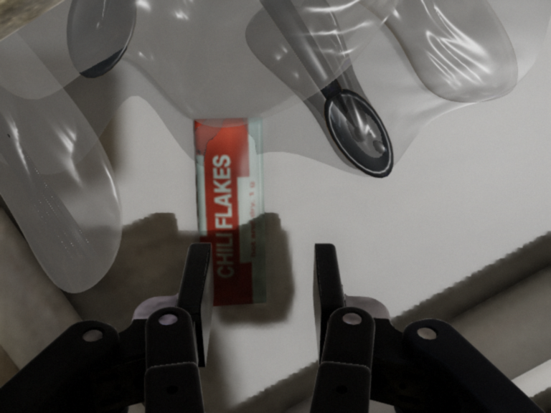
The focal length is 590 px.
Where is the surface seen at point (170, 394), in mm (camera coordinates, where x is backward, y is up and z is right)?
(-123, -39, -22)

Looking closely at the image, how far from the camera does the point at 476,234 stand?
0.23m

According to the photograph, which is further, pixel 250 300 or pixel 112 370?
pixel 250 300

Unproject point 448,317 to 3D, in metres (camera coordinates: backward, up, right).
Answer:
(-0.239, -0.045, 0.070)

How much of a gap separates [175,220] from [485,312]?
0.13 m

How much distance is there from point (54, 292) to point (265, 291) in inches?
3.21

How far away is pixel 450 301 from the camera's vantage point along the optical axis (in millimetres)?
238

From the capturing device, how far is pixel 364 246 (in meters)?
0.23

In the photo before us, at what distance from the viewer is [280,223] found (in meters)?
0.23

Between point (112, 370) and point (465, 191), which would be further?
point (465, 191)

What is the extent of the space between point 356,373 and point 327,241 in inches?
4.14

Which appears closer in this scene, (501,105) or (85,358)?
(85,358)

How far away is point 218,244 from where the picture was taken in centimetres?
22.7

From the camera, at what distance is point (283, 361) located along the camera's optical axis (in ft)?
0.79

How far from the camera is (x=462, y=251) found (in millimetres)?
234

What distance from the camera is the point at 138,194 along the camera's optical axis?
0.23m

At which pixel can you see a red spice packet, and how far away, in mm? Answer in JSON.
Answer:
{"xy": [230, 158], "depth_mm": 220}

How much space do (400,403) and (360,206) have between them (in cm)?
9.2
